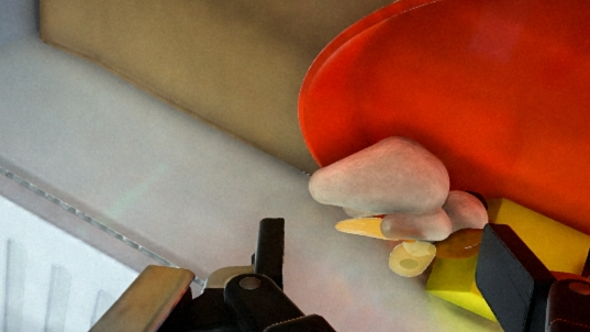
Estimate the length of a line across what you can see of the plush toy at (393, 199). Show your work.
Physical size ≈ 5.8 cm
Edges: (345, 157), (462, 258)
Size in pixels = √((462 − 345)² + (258 − 157)²) = 155 px
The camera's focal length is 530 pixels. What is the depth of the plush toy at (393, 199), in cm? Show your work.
Depth = focal length × physical size ÷ size in pixels = 530 × 5.8 ÷ 155 = 19.8 cm
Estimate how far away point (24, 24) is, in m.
0.238
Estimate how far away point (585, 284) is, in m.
0.124
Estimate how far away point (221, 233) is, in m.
0.201
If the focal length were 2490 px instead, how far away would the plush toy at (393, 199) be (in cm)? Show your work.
Depth = focal length × physical size ÷ size in pixels = 2490 × 5.8 ÷ 155 = 93.2 cm
